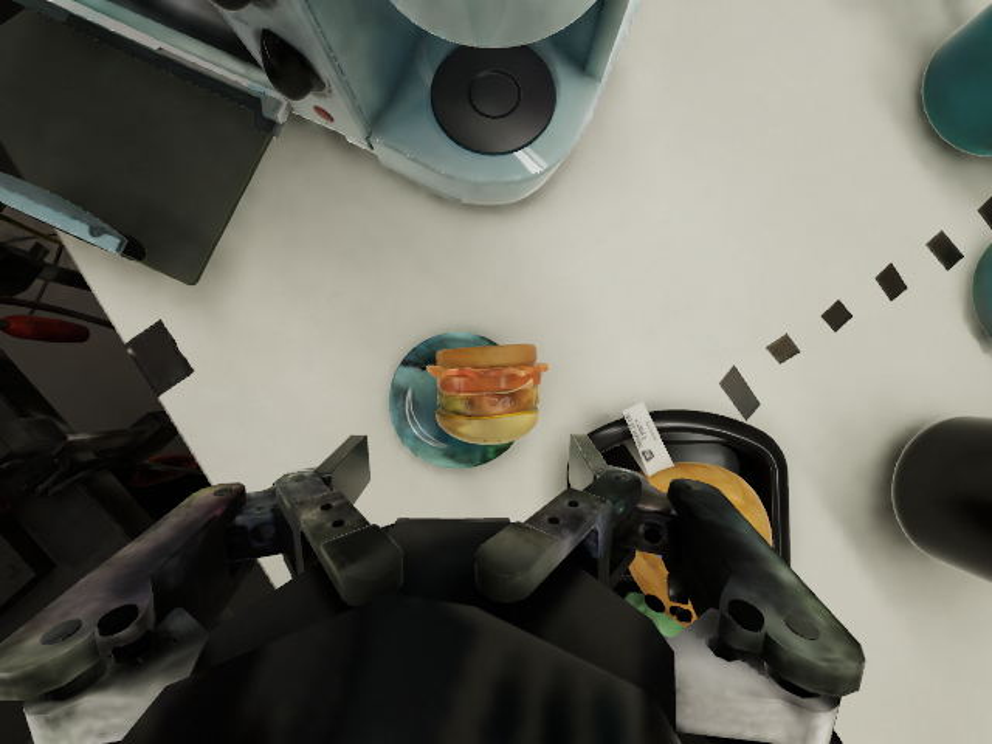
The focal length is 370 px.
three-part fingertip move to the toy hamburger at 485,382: right by 0.5 cm, up by 1.9 cm, forward by 4.7 cm
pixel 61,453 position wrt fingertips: left by 28.0 cm, down by 3.6 cm, forward by 7.3 cm
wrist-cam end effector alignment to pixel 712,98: right by 18.3 cm, up by 22.2 cm
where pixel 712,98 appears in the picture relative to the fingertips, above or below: above
